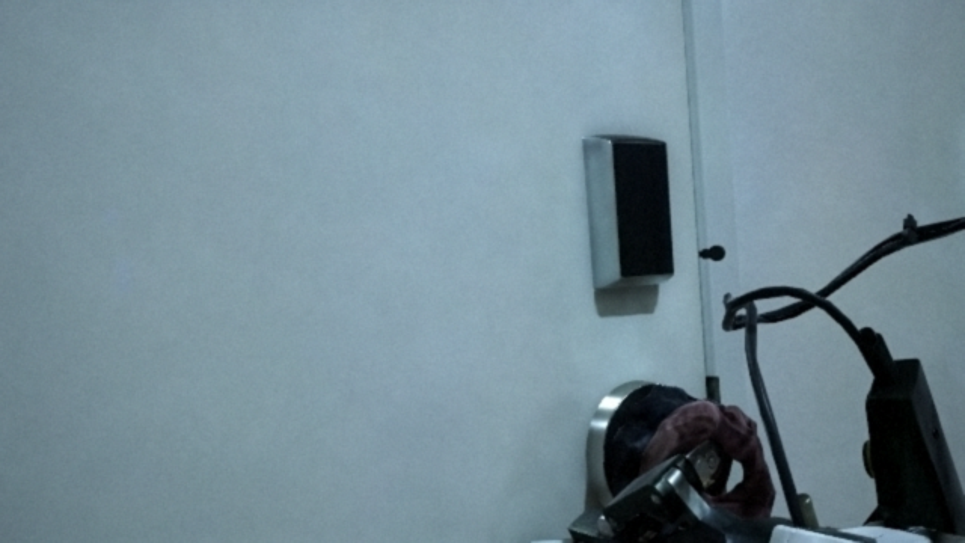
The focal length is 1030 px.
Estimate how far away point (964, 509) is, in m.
0.501
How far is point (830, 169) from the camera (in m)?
0.829
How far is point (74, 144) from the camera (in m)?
0.477
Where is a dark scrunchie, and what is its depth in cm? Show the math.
Location: (634, 438)
Endpoints: (613, 466), (680, 387)
Apparent size = sqrt((680 - 613)**2 + (466 - 387)**2) = 104 px
Physical size ~ 6.7 cm
Distance = focal length * physical size / apparent size = 1030 * 6.7 / 104 = 66.4 cm
